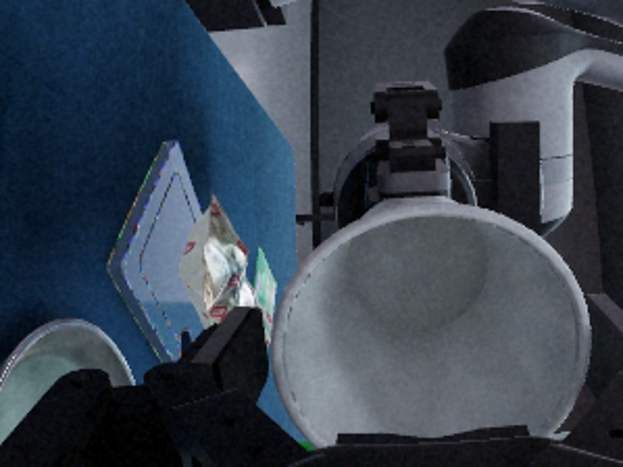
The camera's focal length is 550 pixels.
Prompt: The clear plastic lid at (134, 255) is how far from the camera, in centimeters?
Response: 30.1 cm or so.

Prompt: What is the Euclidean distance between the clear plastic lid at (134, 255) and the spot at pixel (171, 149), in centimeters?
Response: That's roughly 8.8 cm.

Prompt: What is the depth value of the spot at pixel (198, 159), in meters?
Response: That's 0.438 m.

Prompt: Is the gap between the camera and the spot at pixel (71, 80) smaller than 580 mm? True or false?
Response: true

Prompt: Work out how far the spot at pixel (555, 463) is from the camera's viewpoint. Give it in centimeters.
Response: It's 5.8 cm away.

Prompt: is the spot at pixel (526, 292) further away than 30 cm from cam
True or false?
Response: false

